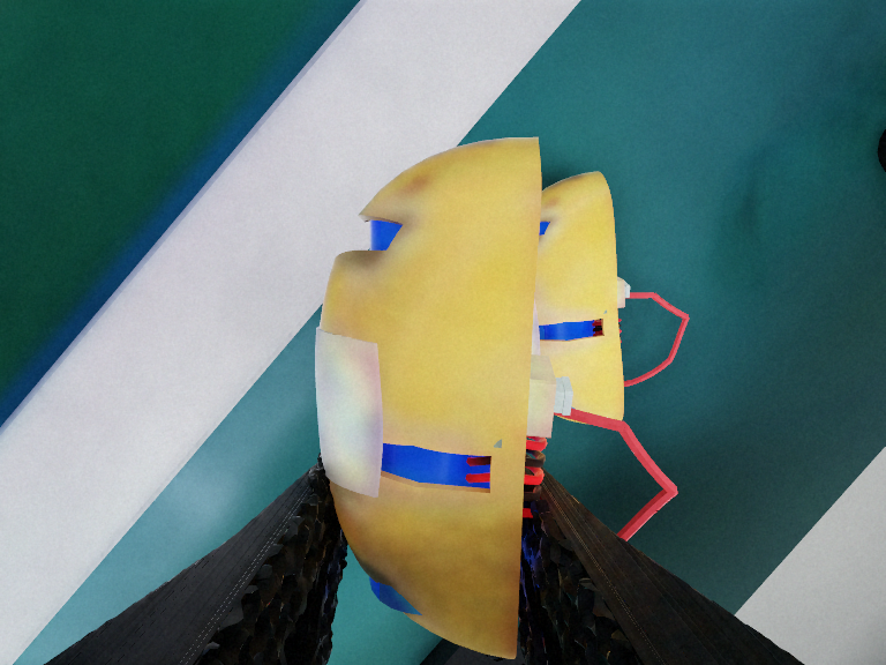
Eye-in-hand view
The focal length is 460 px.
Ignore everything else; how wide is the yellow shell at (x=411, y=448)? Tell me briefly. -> The yellow shell at (x=411, y=448): about 3.9 centimeters.
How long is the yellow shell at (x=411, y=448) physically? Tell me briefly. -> Around 7.9 centimeters long.
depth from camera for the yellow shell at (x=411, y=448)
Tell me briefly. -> Maybe 7.4 centimeters.
